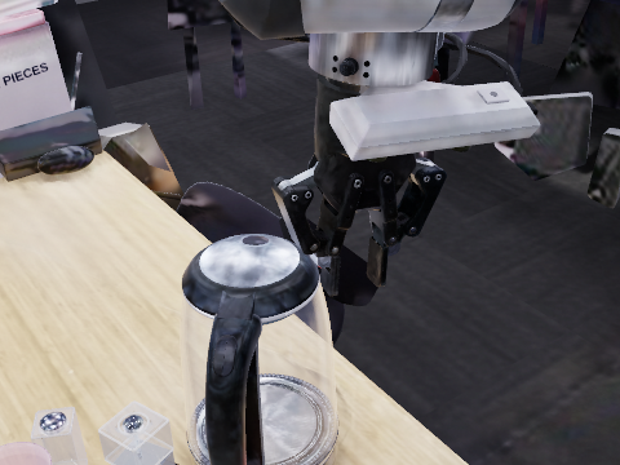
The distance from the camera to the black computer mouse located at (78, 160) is 1.41 m.
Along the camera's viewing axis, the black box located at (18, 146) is 1.43 m out.
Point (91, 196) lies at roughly 1.35 m from the camera.
